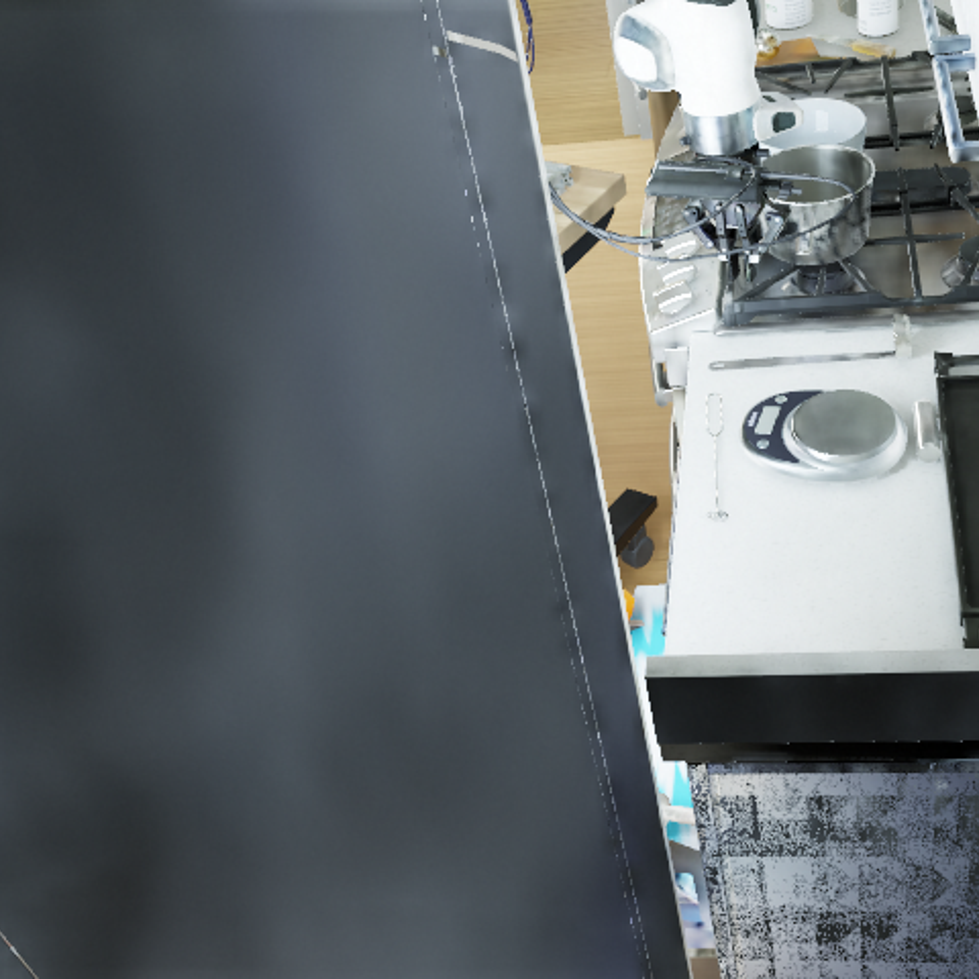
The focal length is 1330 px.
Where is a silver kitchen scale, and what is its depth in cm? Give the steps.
Position in the image: (843, 417)
Edges: (738, 436), (907, 436)
Apparent size = 907 - 738 = 169 px
True size: about 20.2 cm
Distance from the camera = focal length * true size / apparent size = 1330 * 20.2 / 169 = 159.0 cm
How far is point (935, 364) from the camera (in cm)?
168.8
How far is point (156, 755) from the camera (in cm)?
142.5
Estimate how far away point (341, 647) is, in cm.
128.0
